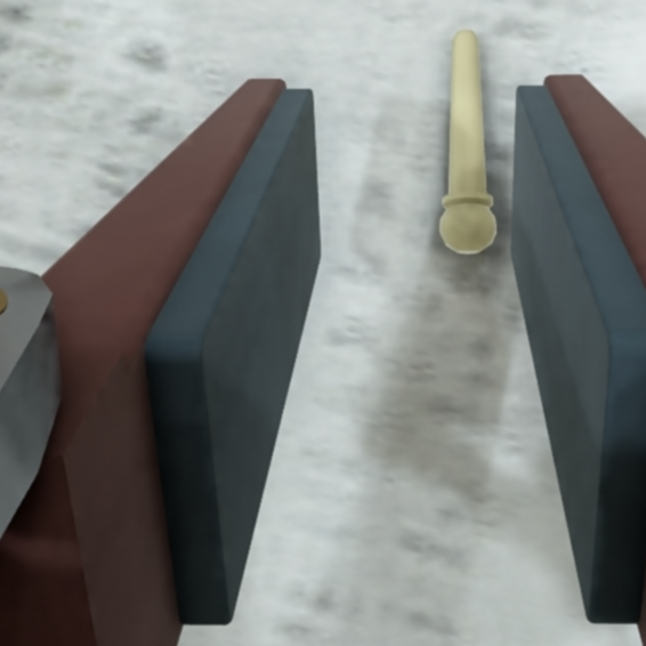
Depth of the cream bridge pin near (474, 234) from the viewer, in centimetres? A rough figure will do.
approximately 13 centimetres

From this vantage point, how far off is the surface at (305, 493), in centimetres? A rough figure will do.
approximately 13 centimetres

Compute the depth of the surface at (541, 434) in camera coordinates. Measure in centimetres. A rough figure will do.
approximately 13 centimetres

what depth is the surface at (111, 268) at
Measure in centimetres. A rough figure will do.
approximately 6 centimetres

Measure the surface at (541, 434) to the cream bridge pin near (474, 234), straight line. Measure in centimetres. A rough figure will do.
approximately 3 centimetres

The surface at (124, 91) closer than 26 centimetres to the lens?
yes

